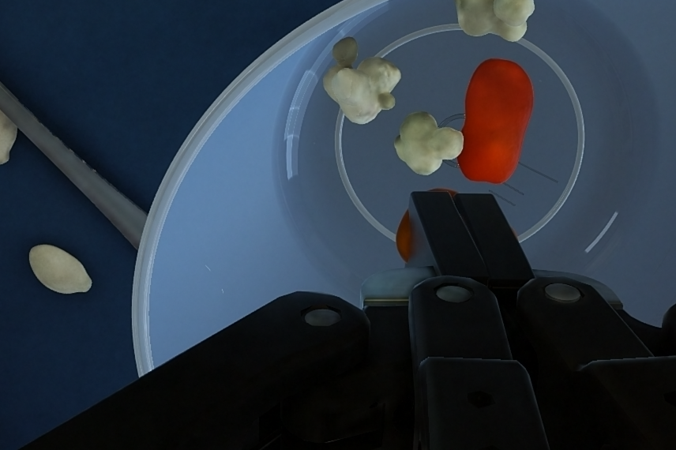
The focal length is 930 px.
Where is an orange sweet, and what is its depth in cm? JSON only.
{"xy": [402, 229], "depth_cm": 16.7}
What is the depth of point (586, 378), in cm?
10.3
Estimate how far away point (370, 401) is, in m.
0.117
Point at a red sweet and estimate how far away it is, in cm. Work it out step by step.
Location: (490, 132)
Edge pixels: (487, 182), (505, 59)
Span in the image = sqrt((505 - 487)^2 + (182 - 59)^2) = 124 px
Real span: about 3.5 cm
Depth = focal length * real span / span in the image = 930 * 3.5 / 124 = 26.2 cm
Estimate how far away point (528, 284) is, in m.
0.127
